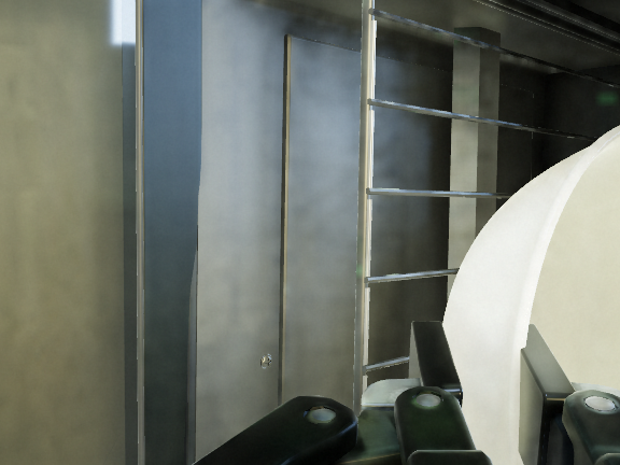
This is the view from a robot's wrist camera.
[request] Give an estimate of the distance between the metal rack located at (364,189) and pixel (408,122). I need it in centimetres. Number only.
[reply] 10.9
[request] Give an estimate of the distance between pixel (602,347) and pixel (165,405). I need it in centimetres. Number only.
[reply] 15.2
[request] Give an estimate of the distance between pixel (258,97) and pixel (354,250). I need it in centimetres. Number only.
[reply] 6.8
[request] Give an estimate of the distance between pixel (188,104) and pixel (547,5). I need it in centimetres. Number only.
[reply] 11.9
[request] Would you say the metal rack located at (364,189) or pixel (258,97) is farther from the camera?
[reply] pixel (258,97)
